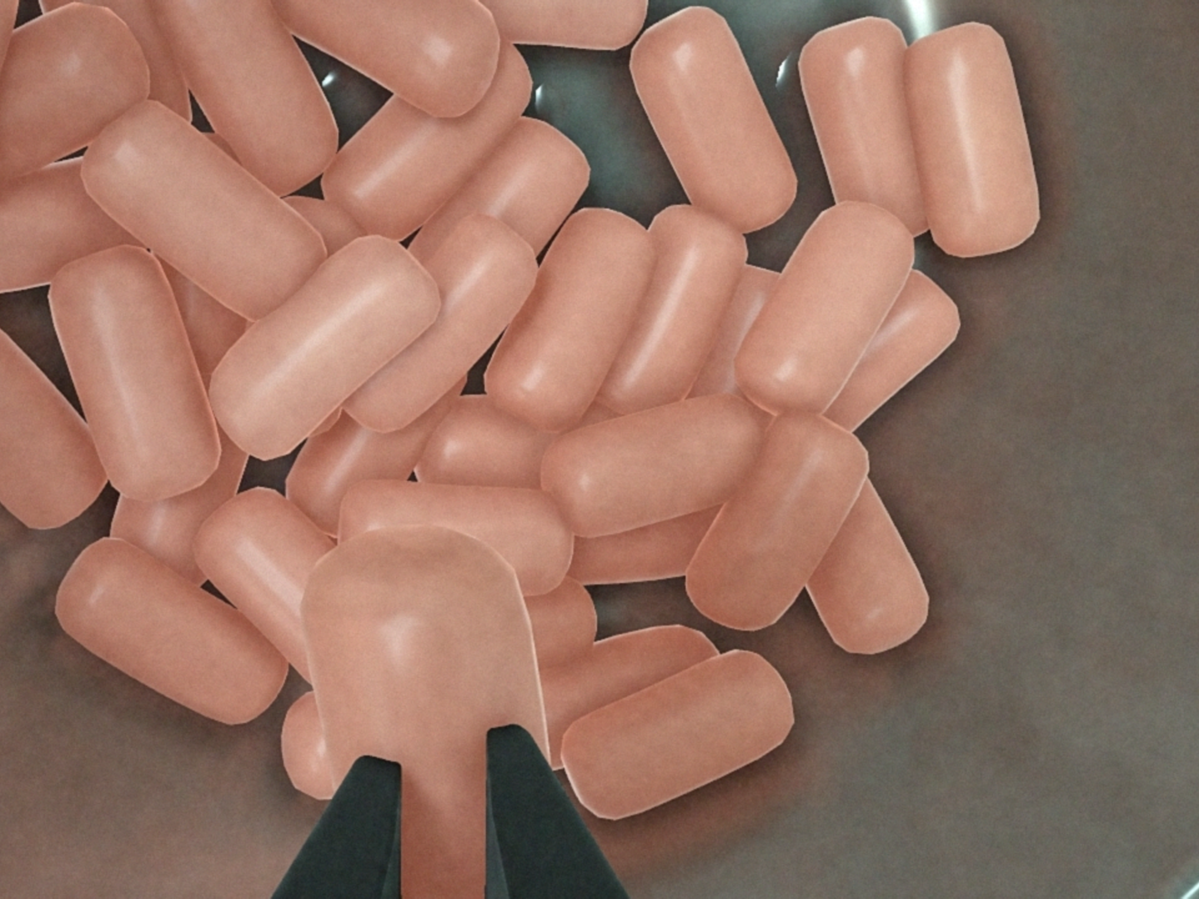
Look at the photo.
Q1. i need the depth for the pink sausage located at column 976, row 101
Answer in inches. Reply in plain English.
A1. The pink sausage located at column 976, row 101 lies at roughly 9.0 in from the camera.

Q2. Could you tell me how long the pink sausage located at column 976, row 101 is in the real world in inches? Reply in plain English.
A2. Lengthwise, the pink sausage located at column 976, row 101 comes in at around 1.5 in.

